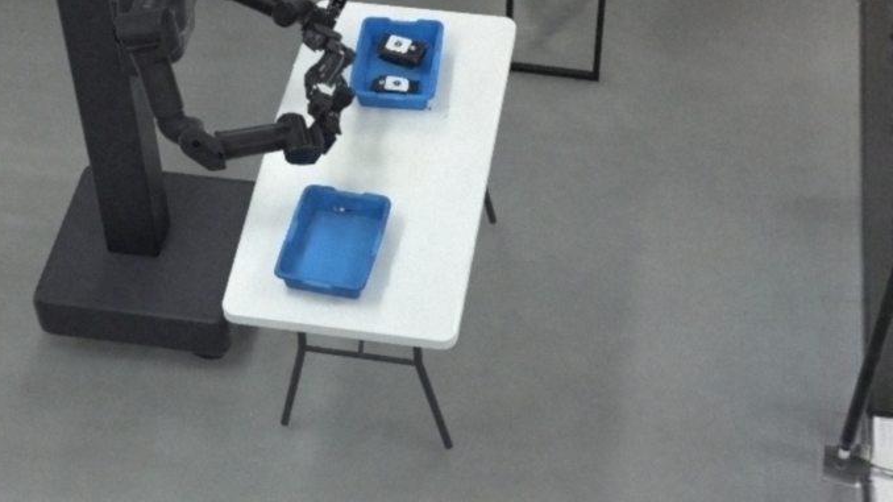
Edge to edge, how wide is the blue bin at (337, 249), in meters? Digits only.
0.24
At what distance from the camera does the blue bin at (337, 249) appear, in meters? Digits only.
4.43
